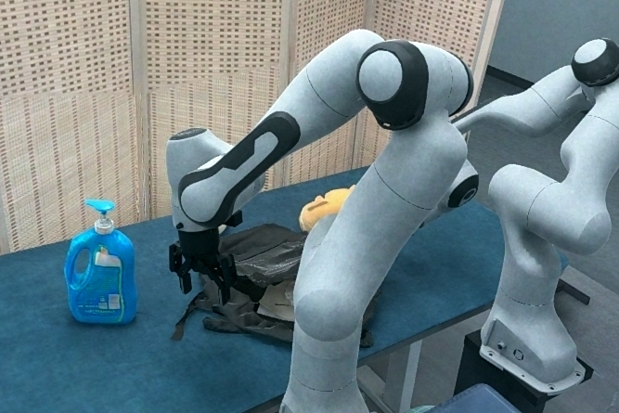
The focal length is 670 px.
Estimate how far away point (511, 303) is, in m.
1.364
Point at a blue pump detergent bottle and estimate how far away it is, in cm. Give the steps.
Location: (113, 271)
Edges: (66, 278), (133, 273)
Size in the image = √((133 − 66)² + (278 − 273)²) = 67 px
Physical size ≈ 13.3 cm
Depth = focal length × physical size / size in the image = 670 × 13.3 / 67 = 133.0 cm
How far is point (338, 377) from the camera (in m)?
1.083
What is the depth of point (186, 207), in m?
1.086
